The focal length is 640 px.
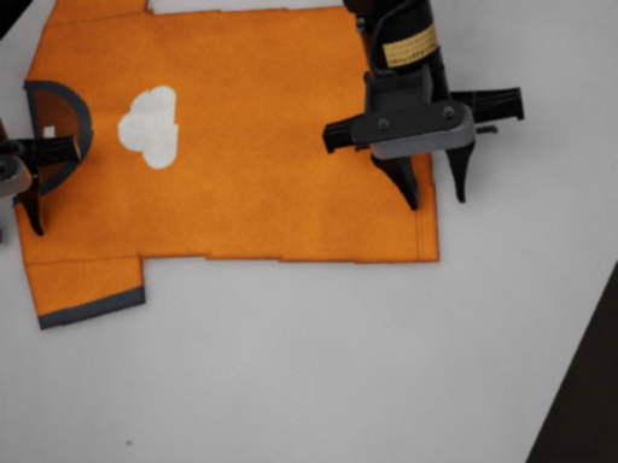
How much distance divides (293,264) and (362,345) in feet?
0.328

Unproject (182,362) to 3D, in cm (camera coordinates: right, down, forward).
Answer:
(-11.5, 11.9, 58.7)

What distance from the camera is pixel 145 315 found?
608 millimetres

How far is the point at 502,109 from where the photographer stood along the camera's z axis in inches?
19.80

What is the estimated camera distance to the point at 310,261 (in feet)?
1.967

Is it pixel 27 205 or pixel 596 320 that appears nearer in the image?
pixel 27 205

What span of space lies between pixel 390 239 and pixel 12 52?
49.5 cm

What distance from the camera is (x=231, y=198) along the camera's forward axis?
634 mm

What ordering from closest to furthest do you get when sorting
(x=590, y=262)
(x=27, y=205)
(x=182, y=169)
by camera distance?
(x=590, y=262), (x=27, y=205), (x=182, y=169)

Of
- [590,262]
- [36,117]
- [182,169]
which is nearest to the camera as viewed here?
[590,262]

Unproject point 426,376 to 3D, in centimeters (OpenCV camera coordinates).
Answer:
(10.1, 12.5, 55.2)

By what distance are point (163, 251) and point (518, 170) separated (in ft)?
1.141

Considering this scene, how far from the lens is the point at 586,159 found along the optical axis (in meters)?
0.602

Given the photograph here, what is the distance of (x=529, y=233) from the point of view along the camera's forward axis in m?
0.585

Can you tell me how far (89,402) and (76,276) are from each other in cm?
12.2

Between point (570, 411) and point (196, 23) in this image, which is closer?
point (196, 23)

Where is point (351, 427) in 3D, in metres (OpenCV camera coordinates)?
(0.036, 0.167, 0.546)

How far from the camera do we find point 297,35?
692 mm

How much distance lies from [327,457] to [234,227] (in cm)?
22.8

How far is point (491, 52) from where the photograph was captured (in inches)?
25.88

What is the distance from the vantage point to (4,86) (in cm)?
73.0

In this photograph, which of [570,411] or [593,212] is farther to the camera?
[570,411]

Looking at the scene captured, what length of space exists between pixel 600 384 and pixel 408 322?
32.53 inches
